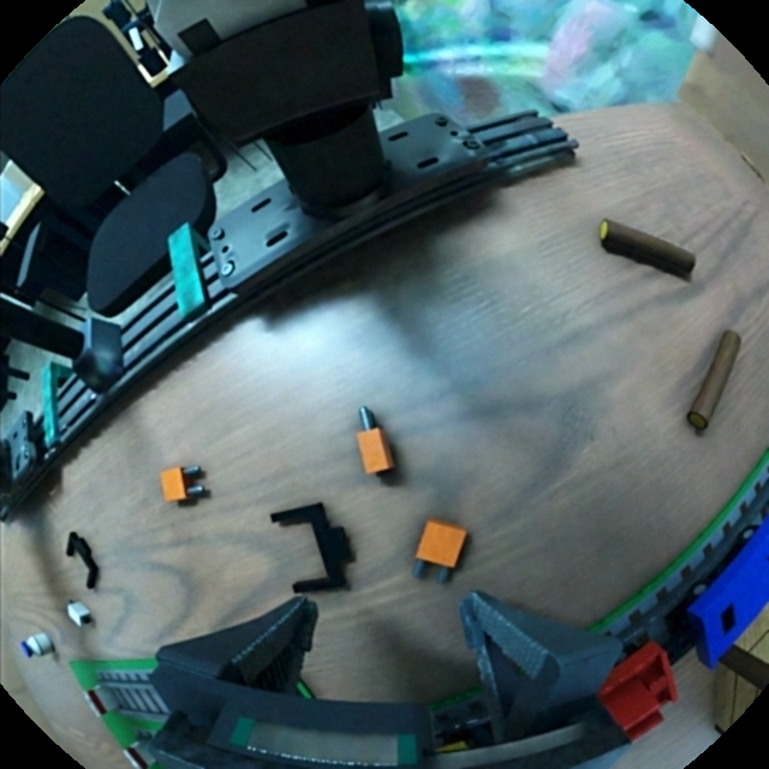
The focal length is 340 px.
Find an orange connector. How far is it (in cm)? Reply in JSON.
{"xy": [376, 459], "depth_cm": 17.2}
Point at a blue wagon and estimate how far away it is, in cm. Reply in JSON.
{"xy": [683, 619], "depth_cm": 11.3}
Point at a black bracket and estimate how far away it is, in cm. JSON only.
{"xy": [334, 546], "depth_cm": 17.9}
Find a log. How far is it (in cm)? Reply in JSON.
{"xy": [728, 341], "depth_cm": 15.1}
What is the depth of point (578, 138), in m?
0.22
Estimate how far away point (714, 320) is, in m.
0.17
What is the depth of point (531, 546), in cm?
16.9
